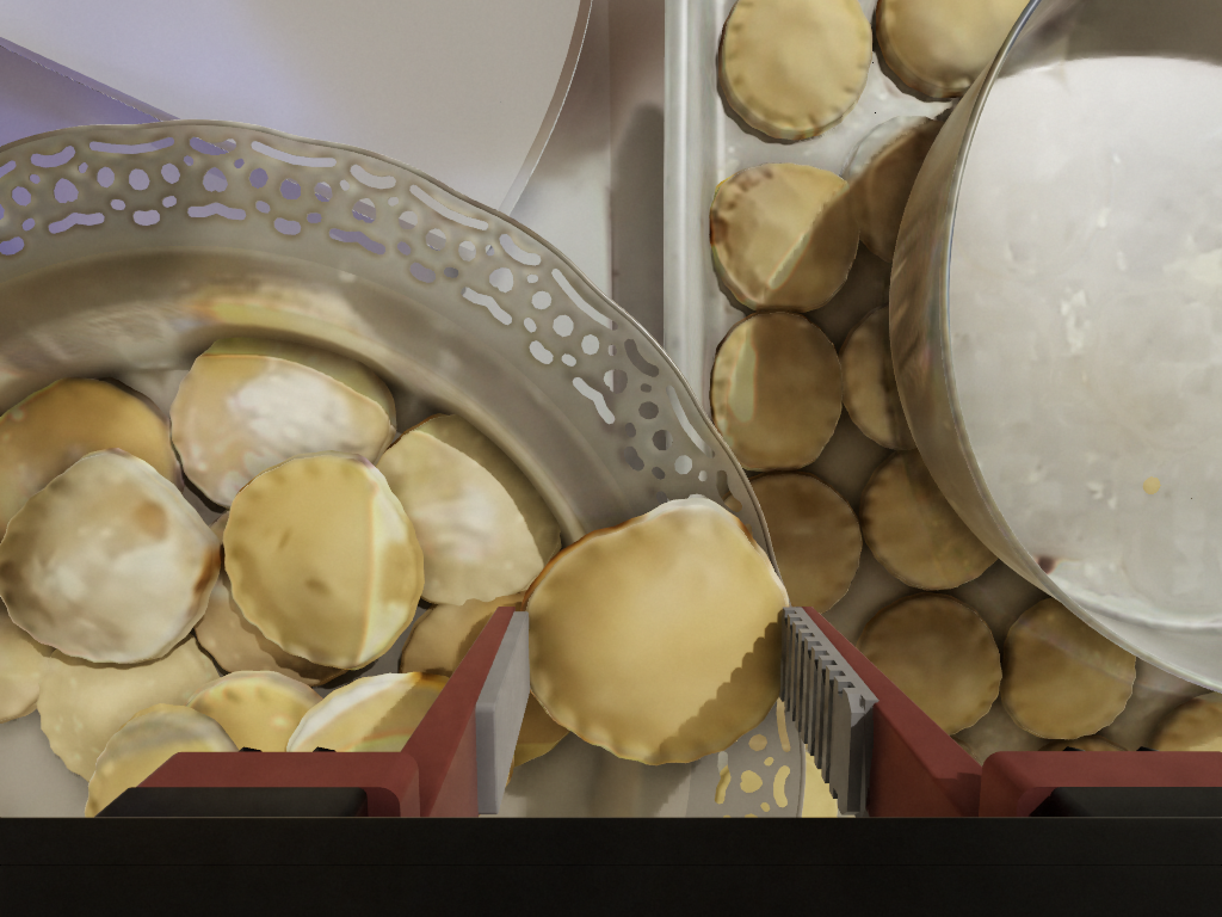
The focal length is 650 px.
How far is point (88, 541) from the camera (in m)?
0.158
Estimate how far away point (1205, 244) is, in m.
0.228
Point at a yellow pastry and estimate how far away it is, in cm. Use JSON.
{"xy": [658, 619], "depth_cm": 13.1}
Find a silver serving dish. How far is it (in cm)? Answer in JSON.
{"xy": [213, 281], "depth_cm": 15.2}
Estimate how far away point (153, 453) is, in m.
0.171
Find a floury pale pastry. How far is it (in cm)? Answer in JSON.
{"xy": [104, 570], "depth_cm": 15.9}
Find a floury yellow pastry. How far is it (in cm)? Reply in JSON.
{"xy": [316, 402], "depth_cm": 16.6}
